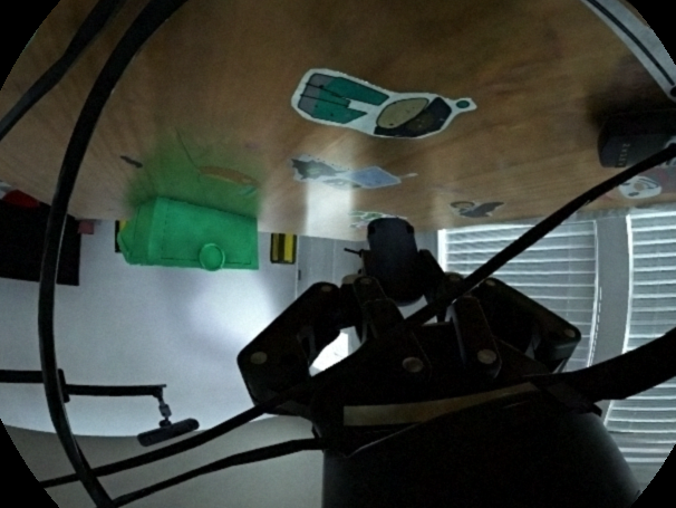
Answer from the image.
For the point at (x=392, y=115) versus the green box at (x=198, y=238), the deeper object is the green box at (x=198, y=238).
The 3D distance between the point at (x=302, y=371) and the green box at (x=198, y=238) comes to 206 millimeters.
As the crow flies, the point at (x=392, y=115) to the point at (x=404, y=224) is 97 millimeters.
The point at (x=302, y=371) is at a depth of 74 millimeters.
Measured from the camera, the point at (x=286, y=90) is 76 millimeters away.
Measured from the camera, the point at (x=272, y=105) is 84 millimeters away.
